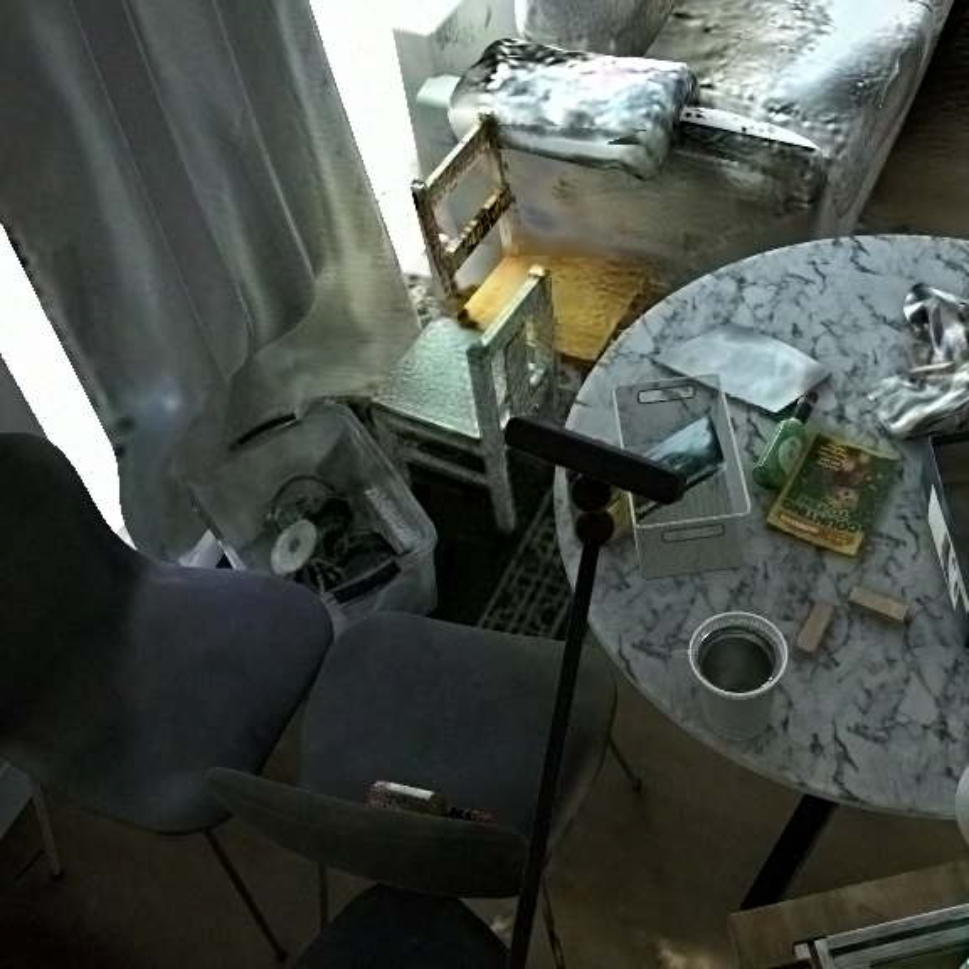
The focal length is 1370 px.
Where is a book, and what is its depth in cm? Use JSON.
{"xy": [838, 503], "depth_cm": 192.4}
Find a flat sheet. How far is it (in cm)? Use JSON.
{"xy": [752, 354], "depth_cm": 210.6}
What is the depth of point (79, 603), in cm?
218.8
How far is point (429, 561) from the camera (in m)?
2.612
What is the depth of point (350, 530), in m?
2.867
